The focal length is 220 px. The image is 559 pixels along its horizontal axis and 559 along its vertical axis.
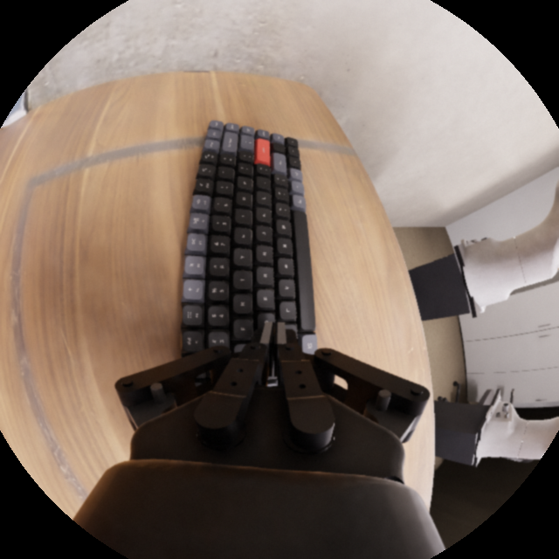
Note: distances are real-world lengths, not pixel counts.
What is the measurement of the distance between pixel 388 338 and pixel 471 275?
12.38 inches

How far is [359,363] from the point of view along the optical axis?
9.0 cm

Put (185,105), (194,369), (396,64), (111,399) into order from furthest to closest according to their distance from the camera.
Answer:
(396,64) > (185,105) > (111,399) > (194,369)

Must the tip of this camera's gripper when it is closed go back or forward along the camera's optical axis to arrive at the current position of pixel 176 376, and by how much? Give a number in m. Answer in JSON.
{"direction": "back", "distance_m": 0.069}

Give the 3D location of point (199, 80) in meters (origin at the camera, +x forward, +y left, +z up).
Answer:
(0.240, 0.133, 0.331)

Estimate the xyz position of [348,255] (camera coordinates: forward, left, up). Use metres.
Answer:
(0.244, -0.081, 0.028)

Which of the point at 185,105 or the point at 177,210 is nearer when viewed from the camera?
the point at 177,210

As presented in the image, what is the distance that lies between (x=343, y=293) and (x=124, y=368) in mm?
224

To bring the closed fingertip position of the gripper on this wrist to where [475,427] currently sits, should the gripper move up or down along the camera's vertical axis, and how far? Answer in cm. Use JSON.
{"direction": "down", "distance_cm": 37.4}

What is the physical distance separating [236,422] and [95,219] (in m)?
0.22

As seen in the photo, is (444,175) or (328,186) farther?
(444,175)

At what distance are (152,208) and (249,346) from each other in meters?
0.16

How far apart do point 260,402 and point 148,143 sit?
0.900 ft

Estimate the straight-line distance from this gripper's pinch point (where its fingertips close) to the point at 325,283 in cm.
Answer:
9.9

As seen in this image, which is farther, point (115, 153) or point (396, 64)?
point (396, 64)

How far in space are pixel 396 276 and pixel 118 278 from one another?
0.32 m

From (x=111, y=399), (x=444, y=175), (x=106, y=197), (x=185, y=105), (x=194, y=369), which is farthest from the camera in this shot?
(x=444, y=175)

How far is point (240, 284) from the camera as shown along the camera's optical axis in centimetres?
16.9

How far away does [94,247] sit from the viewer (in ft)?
0.48

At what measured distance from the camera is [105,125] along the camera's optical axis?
16.9 centimetres

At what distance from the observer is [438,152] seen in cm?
64.6

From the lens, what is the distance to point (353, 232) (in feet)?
0.84

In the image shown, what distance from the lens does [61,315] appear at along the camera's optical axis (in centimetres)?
12.2

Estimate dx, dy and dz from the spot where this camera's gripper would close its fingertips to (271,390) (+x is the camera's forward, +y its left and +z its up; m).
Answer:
(-0.072, 0.000, -0.001)

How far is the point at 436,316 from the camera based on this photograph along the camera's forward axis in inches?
17.45

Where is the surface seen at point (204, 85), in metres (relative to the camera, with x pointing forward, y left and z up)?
(0.240, 0.121, 0.315)

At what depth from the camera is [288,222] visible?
0.660 ft
